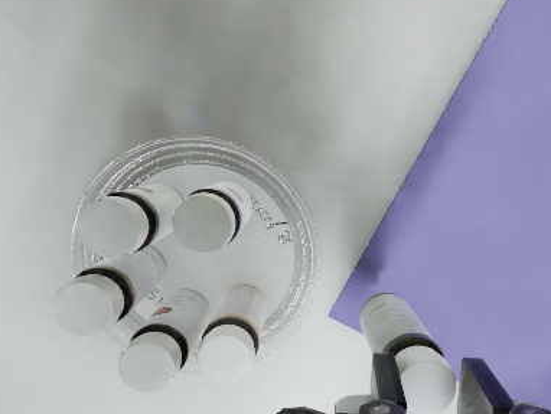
Which object lies further away from the lens, the white bottle at (x=382, y=326) or the spot at (x=364, y=279)? Return JSON.
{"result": "spot at (x=364, y=279)"}
Which object lies further away from the lens, the spot at (x=410, y=9) or the spot at (x=416, y=411)? Return JSON.
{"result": "spot at (x=410, y=9)"}
Which object lies further away from the lens, the spot at (x=341, y=227) or the spot at (x=196, y=219)? Return JSON.
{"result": "spot at (x=341, y=227)"}
Depth to the spot at (x=365, y=199), please. Measure in centimeters. Return JSON.
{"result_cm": 26.6}
I'm wondering how far the spot at (x=364, y=279) is from the white bottle at (x=382, y=326). Measure in centimeters. Return JSON.
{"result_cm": 8.2}
Estimate the distance that separates the spot at (x=410, y=9) and the spot at (x=0, y=322). Measure in centimeters. Return JSON.
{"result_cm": 26.3}
From where this photo was taken, how far away is the spot at (x=0, y=322) (centimeters)? Return JSON.
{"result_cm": 28.1}
